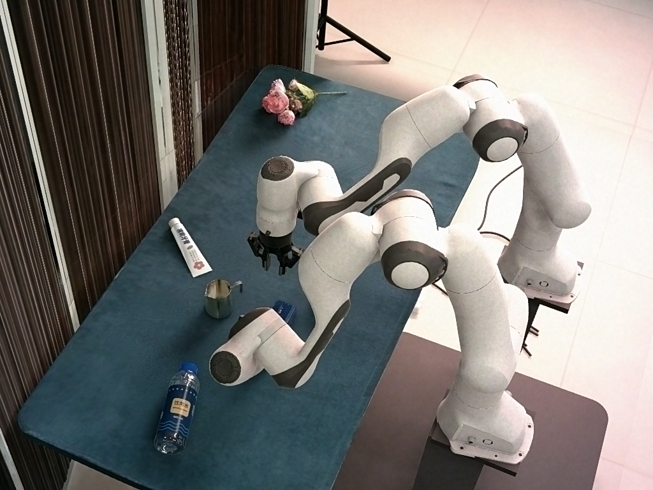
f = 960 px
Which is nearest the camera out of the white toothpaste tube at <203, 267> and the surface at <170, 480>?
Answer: The surface at <170, 480>
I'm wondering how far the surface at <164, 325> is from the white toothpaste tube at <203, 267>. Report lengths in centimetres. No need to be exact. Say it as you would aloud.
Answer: Twenty centimetres
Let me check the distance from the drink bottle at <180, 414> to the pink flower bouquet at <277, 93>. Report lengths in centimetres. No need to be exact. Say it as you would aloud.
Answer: One hundred seven centimetres
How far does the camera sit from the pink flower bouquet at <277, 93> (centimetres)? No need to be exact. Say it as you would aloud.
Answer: Two hundred seventy-nine centimetres
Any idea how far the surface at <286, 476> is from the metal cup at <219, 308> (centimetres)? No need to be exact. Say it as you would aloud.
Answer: Forty-six centimetres
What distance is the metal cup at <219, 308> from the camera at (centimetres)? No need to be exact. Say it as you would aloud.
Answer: Two hundred thirty-five centimetres
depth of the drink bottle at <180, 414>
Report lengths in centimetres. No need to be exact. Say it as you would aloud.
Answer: Two hundred twelve centimetres
